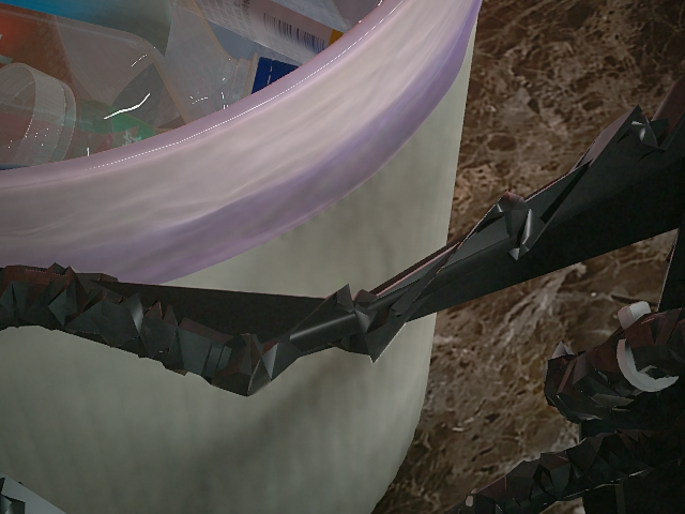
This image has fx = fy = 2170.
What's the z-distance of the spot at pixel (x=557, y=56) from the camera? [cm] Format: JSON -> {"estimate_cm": 85.3}
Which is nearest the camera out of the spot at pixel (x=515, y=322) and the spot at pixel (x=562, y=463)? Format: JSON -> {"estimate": "spot at pixel (x=562, y=463)"}
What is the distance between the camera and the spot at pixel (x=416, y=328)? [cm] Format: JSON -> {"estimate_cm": 66.8}
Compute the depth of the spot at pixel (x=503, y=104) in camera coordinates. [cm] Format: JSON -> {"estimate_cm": 84.1}
